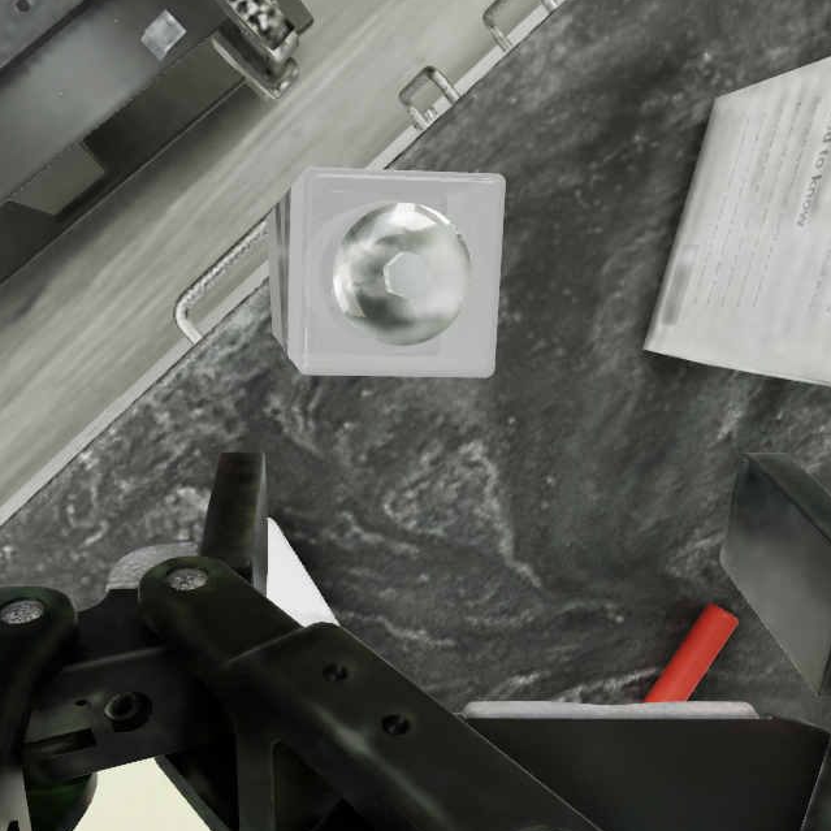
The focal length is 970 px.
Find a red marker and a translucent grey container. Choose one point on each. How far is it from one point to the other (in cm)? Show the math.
Red marker: at (697, 652), depth ~ 39.1 cm
Translucent grey container: at (437, 271), depth ~ 21.0 cm
Offset across the image ~ 17.3 cm
Depth offset = 39.1 - 21.0 = 18.1 cm
Straight-line distance = sqrt(offset across the image**2 + depth offset**2) = sqrt(17.3**2 + 18.1**2) = 25.0 cm
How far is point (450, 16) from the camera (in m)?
1.169
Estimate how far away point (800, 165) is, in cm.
29.6
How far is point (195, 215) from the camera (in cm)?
118.4
